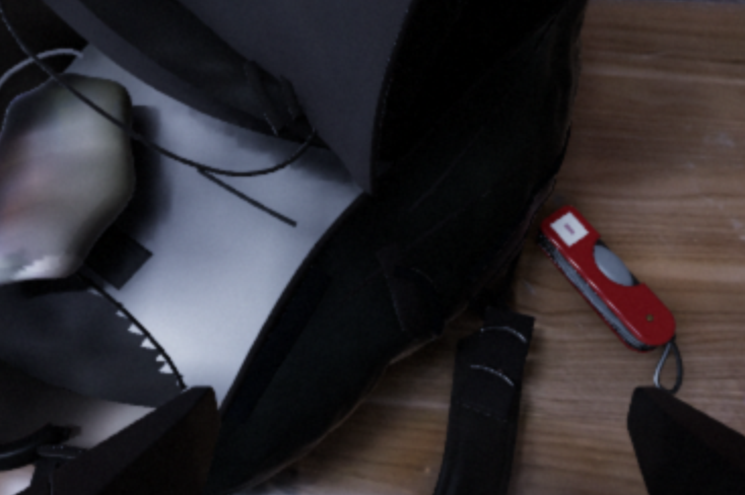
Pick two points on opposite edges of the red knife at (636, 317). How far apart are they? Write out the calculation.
True size ≈ 13.8 cm
Edge pixels: (550, 215), (683, 373)
Size in the image = √((683 − 550)² + (373 − 215)²) = 207 px
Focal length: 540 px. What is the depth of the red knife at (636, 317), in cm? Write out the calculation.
Depth = focal length × true size / size in the image = 540 × 13.8 / 207 = 36.0 cm
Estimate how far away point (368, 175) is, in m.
0.265
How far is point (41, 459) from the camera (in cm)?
28.2
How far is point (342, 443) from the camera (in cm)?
34.9
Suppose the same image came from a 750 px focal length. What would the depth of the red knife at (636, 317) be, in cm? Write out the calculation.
Depth = focal length × true size / size in the image = 750 × 13.8 / 207 = 50.0 cm
